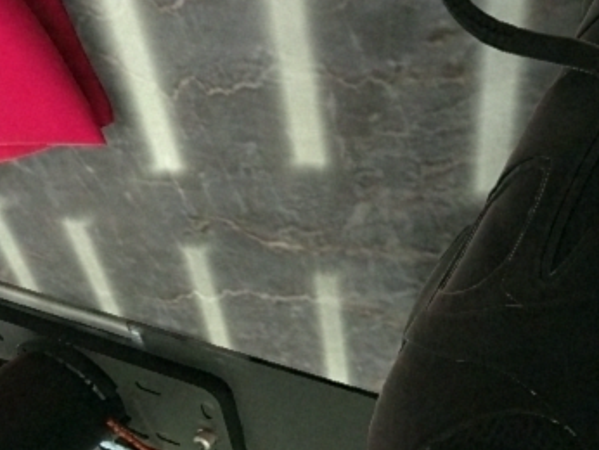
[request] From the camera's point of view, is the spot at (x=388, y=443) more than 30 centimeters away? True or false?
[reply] False
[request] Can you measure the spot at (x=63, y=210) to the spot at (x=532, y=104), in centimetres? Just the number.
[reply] 21.2
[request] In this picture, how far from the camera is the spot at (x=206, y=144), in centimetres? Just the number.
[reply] 21.8
